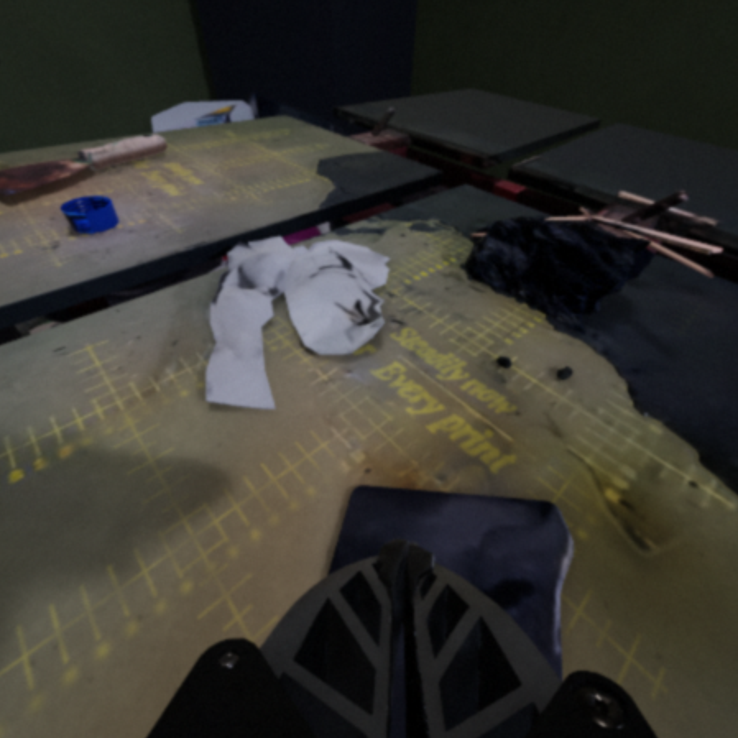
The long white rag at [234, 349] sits 25.0 cm from the camera.
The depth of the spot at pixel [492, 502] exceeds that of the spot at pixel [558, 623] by 3.3 cm.
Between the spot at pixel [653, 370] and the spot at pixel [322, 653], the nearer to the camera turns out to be the spot at pixel [322, 653].
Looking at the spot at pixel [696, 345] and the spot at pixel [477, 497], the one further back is the spot at pixel [696, 345].
